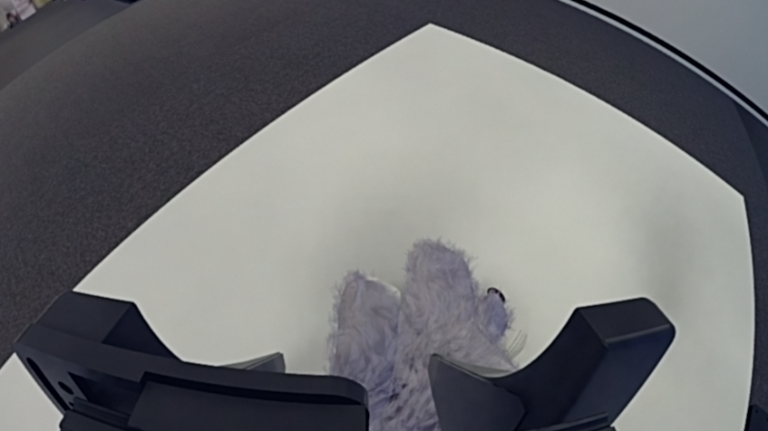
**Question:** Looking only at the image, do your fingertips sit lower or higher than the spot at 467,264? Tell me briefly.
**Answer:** The fingertips are lower in the image.

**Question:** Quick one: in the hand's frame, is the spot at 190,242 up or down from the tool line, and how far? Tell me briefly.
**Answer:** The gripper should go 6.8 centimetres down.

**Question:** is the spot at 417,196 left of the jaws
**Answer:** No

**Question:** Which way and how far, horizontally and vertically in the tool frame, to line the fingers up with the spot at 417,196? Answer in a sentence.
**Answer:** It's 6.8 centimetres to the right and 4.4 centimetres down in the gripper's frame.

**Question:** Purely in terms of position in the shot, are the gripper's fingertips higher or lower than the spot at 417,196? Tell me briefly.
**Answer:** In the shot, the gripper's fingertips appear lower than the spot at 417,196.

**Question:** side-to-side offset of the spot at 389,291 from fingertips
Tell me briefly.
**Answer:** Probably 1.9 centimetres to the right.

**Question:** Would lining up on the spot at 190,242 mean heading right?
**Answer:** No

